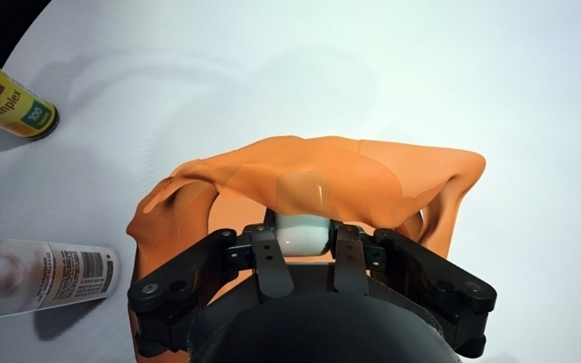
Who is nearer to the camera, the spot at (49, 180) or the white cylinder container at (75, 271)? The white cylinder container at (75, 271)
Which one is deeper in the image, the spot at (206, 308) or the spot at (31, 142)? The spot at (31, 142)
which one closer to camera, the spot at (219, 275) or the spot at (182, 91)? The spot at (219, 275)
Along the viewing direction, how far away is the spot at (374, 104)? 30.8 cm
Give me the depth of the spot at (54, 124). 29.3 cm
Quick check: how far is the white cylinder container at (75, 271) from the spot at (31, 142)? 19.6 cm
